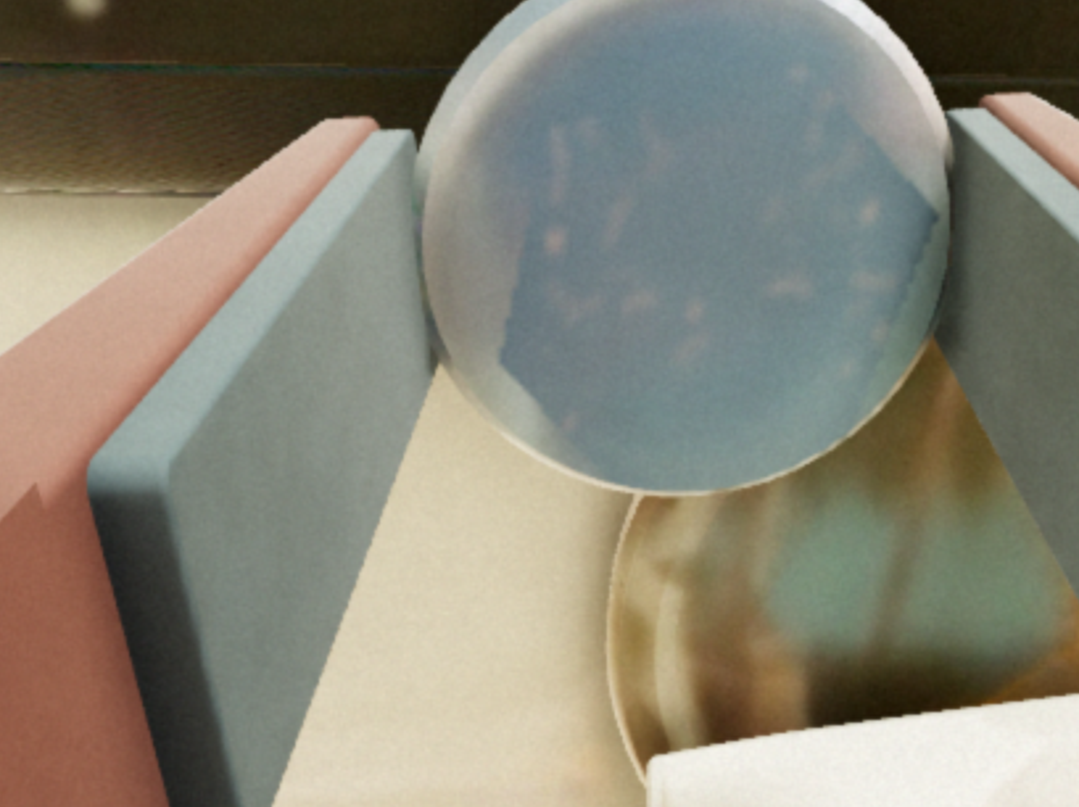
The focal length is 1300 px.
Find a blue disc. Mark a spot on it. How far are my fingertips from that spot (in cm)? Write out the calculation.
Where the fingertips would meet: pixel (684, 234), depth ≈ 10.7 cm
Blue disc: pixel (621, 251), depth ≈ 10.0 cm
Ahead = object depth − fingertip depth = 10.0 − 10.7 = -0.7 cm
Right of the fingertips ≈ -0.5 cm
Down from the fingertips ≈ 0.2 cm
Total distance = √(ahead² + right² + down²) = √((-0.7)² + (-0.5)² + 0.2²) = 0.9 cm
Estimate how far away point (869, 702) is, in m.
0.17
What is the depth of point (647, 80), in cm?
9.5
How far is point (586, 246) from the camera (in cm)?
10.0
